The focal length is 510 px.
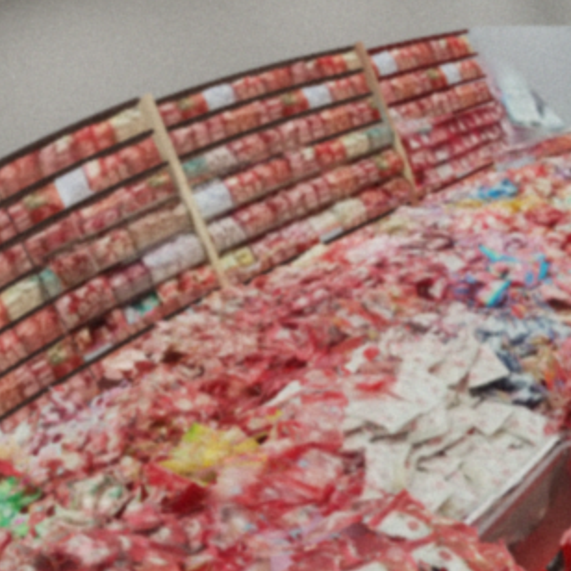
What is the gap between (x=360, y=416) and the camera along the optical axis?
0.55 m

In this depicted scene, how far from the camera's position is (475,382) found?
21.93 inches

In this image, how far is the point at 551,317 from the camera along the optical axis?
644 millimetres

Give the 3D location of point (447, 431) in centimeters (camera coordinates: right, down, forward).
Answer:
(17.2, 14.8, 49.7)

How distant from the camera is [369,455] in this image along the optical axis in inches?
19.85

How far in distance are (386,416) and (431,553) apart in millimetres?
209

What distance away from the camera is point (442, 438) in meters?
0.51

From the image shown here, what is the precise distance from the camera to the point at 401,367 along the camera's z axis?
608 millimetres

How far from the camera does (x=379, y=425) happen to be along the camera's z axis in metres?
0.52

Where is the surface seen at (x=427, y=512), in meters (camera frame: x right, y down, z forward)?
(0.114, 0.177, 0.362)

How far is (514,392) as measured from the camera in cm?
55.5

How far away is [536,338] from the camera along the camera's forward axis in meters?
0.61

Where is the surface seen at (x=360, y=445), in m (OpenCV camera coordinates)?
(0.082, 0.171, 0.522)
